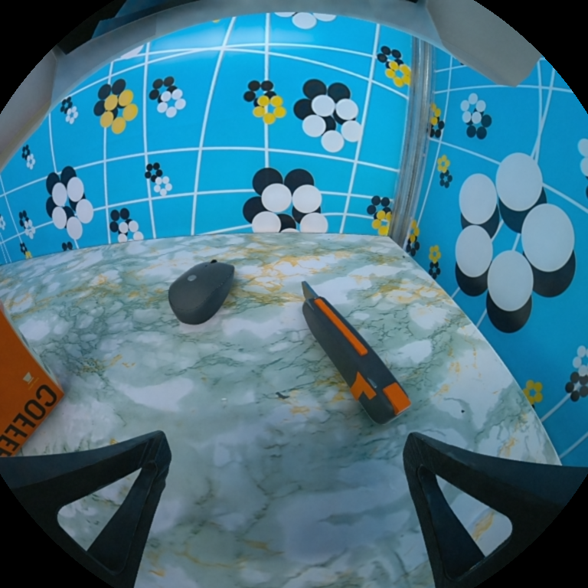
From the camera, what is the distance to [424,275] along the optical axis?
12.31 inches

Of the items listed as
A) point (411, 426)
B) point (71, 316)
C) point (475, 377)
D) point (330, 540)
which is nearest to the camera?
point (330, 540)

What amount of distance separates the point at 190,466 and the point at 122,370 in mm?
103

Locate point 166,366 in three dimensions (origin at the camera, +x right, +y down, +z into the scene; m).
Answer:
(-0.103, 0.058, 0.167)

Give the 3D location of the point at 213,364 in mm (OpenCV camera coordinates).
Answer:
(-64, 56, 174)

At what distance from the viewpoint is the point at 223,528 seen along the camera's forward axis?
79 mm

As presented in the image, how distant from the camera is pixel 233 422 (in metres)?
0.14

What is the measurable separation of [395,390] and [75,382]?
0.25m

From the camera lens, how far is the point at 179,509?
0.272 ft

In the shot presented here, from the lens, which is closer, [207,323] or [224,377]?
[224,377]

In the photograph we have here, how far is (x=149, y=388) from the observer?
14.8 cm

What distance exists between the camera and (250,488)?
0.10 meters

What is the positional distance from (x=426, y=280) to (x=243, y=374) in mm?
273

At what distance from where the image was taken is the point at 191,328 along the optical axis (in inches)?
8.07

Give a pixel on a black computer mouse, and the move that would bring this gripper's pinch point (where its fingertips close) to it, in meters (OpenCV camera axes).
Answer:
(213, 282), offset (-0.072, -0.072, 0.139)

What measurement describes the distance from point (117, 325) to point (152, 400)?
0.349ft

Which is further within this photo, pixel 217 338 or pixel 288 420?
pixel 217 338

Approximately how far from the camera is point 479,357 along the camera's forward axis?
0.18m
